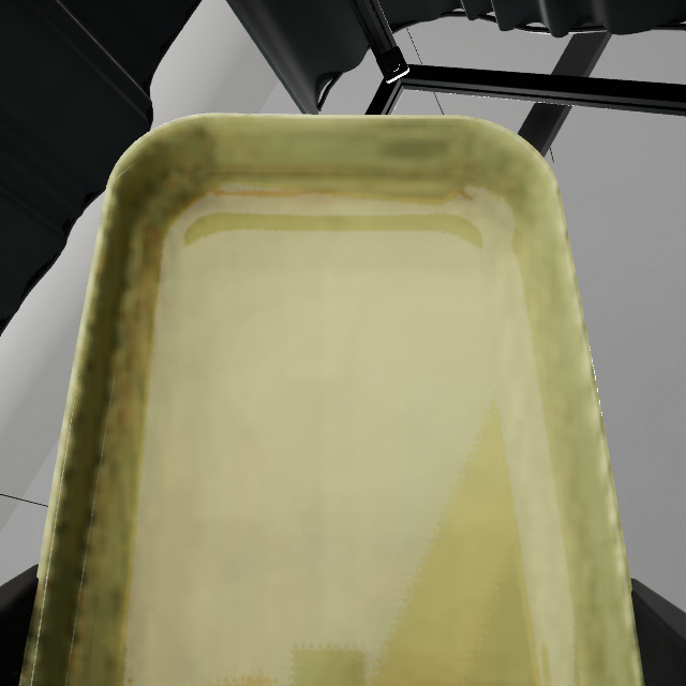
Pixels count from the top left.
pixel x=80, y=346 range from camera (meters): 0.111
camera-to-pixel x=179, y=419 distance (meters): 0.126
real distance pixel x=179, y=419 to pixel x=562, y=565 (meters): 0.071
